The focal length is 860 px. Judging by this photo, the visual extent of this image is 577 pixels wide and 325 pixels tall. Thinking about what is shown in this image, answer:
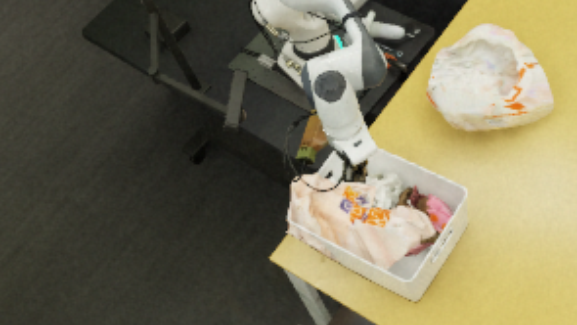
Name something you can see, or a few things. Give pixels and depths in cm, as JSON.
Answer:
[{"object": "white basket", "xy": [417, 282], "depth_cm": 206.1}, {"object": "white plastic bag", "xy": [480, 71], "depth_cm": 242.8}]

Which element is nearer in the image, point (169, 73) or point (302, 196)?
point (302, 196)

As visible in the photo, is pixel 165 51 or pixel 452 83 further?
pixel 165 51

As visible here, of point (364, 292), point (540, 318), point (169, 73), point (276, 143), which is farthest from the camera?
point (169, 73)

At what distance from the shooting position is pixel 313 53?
2.480 m

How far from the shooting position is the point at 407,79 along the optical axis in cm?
253.3

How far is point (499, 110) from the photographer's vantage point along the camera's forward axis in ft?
7.378

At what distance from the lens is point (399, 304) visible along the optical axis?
2159mm

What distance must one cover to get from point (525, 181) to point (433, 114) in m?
0.342

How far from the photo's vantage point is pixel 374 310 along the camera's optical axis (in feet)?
7.117

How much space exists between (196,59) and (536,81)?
44.05 inches

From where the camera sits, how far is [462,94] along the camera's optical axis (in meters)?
2.291

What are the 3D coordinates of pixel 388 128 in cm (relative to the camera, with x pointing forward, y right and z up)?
(245.7, 28.5, 9.8)

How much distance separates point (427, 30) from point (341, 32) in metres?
0.274

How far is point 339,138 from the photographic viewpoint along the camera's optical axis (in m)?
1.807

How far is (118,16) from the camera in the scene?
10.002 feet

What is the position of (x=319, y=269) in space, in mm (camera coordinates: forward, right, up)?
(2273, 82, -278)

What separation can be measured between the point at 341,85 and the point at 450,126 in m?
0.769
